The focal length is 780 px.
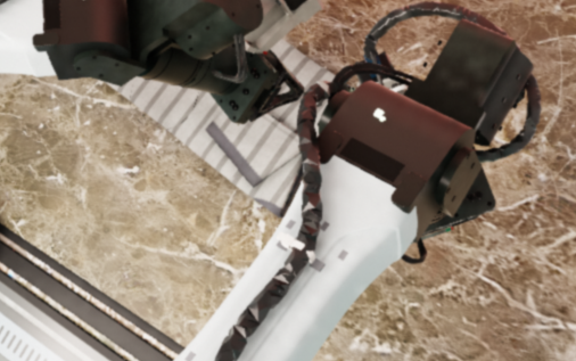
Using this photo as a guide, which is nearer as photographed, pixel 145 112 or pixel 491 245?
pixel 491 245

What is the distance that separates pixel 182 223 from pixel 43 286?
0.195 metres

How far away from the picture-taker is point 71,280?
944 millimetres

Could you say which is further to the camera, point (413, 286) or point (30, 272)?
point (30, 272)

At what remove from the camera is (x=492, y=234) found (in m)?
0.813

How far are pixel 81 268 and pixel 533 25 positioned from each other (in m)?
0.593

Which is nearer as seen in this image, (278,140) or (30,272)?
(278,140)

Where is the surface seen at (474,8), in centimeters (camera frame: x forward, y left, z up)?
(88.5, -20.9, 19.3)

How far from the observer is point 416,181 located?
0.413m

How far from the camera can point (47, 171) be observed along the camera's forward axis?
0.999 metres

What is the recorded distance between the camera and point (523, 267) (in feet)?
2.608

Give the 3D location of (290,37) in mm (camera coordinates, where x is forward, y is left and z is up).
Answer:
(945, -3, 174)

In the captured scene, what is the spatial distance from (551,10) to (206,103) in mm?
403

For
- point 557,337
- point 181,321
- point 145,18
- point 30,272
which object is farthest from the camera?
point 30,272

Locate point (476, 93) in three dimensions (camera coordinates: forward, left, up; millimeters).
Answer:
(482, -115, 53)

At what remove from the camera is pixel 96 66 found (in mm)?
627

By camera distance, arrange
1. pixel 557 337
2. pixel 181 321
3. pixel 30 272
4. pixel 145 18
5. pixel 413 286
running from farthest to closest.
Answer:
pixel 30 272
pixel 181 321
pixel 413 286
pixel 557 337
pixel 145 18

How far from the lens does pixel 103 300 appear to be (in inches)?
36.36

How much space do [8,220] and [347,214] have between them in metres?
0.704

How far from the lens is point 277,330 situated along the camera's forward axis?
1.274ft

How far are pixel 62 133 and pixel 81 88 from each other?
0.214 ft

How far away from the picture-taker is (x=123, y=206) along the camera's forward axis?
37.44 inches

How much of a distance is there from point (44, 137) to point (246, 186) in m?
0.302
